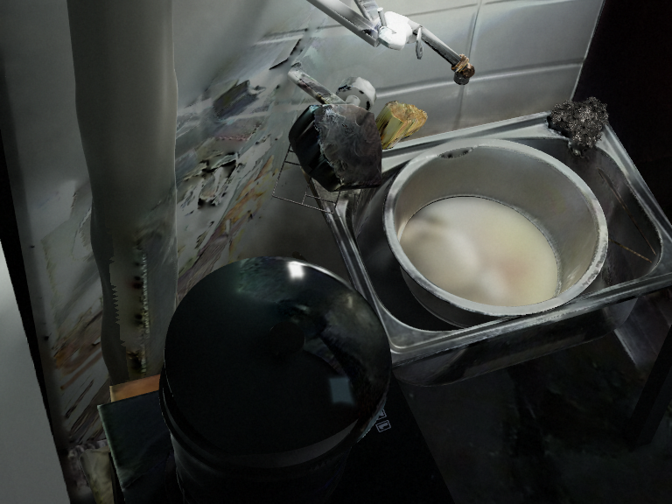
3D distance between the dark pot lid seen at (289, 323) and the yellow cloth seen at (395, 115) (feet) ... 2
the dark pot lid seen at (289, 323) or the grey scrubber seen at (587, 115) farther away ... grey scrubber
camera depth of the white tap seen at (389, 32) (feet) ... 6
